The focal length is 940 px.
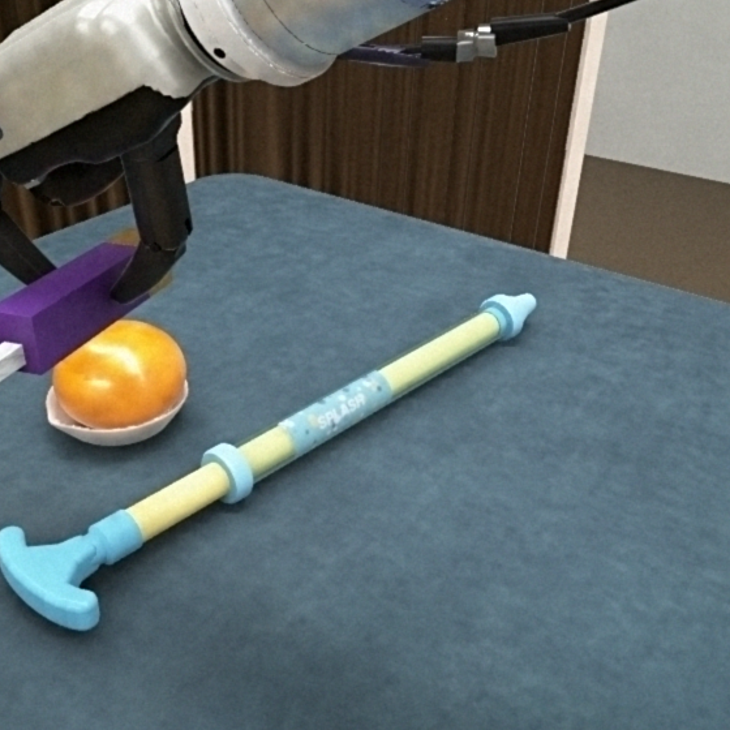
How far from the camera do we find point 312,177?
119.7 centimetres

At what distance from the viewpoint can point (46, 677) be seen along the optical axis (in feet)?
1.38

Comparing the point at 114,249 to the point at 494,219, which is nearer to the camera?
the point at 114,249

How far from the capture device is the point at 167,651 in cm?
43.3

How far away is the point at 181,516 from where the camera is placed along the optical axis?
491 mm

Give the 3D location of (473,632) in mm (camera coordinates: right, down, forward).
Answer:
(51, 125, 446)

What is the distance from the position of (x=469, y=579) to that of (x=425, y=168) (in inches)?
33.07

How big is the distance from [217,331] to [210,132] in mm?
527

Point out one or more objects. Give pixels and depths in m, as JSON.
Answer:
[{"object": "water gun", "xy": [336, 411], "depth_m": 0.559}]

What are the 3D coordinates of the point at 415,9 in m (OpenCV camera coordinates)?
(0.014, -0.102, 0.264)

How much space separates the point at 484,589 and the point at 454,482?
85mm

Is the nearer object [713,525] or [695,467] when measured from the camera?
[713,525]

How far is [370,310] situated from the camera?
2.380 ft

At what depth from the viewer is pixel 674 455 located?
57.1 cm

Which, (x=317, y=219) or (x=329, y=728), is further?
(x=317, y=219)

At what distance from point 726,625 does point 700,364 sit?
25.6 centimetres

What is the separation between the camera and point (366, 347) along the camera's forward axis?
676 millimetres

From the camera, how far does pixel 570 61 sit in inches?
47.97
